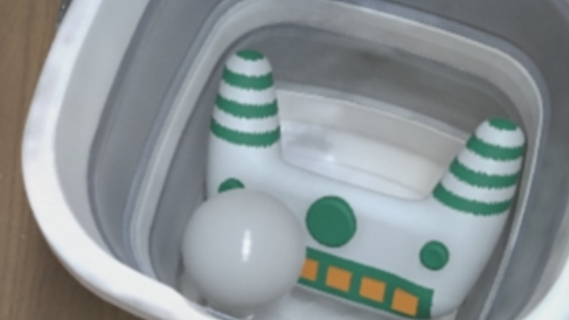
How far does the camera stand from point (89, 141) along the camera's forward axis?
54.7cm

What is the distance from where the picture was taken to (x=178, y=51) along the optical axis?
0.611m

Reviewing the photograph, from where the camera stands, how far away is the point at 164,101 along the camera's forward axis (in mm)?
611

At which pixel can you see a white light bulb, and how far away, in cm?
(249, 268), 58.6 cm

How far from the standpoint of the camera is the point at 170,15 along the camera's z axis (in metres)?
0.596

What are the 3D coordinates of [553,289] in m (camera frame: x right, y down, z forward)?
(0.100, 0.048, 0.477)

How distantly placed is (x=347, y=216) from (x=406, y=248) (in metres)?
0.033

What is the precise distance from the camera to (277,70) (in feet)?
2.270

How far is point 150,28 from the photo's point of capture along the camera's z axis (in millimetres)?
583

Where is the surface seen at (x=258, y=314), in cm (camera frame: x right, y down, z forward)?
(-1.4, 8.3, 68.1)

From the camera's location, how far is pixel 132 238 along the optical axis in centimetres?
58.8

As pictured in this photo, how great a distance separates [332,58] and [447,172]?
0.099 metres

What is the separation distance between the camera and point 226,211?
59.4 centimetres

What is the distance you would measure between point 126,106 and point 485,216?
17.7 centimetres

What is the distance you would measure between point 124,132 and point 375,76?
16.1 centimetres
